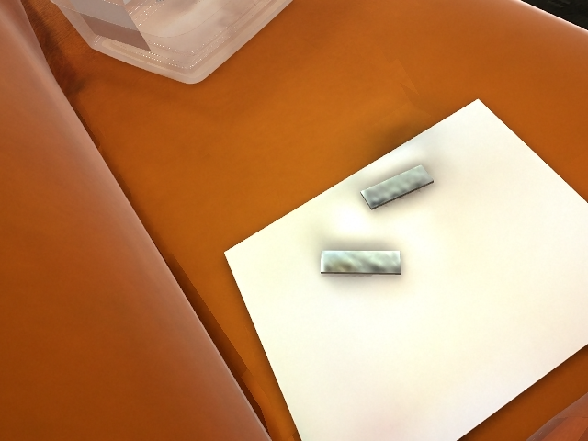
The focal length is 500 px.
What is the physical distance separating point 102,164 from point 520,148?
37.7 cm

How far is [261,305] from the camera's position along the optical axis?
394 millimetres

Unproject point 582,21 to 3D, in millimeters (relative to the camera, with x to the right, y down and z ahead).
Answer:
(729, -503, 1269)

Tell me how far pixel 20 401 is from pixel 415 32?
1.744 ft

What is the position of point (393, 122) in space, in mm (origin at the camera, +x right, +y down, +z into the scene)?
(96, -95, 484)

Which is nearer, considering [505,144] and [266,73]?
[505,144]

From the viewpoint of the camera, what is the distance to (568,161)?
0.426 metres

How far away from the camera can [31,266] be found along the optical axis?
0.226 metres

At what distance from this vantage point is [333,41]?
578 mm

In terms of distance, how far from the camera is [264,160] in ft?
1.598

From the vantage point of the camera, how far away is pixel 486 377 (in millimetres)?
335

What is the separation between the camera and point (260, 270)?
16.20 inches

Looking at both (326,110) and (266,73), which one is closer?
(326,110)

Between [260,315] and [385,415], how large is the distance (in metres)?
0.117

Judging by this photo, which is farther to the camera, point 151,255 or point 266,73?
point 266,73

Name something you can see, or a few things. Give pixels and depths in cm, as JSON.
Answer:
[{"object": "metal strip", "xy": [372, 265], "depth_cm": 39.3}, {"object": "white sheet", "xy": [501, 258], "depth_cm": 38.0}]

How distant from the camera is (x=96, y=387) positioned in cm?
19.7

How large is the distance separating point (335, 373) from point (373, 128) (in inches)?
9.50
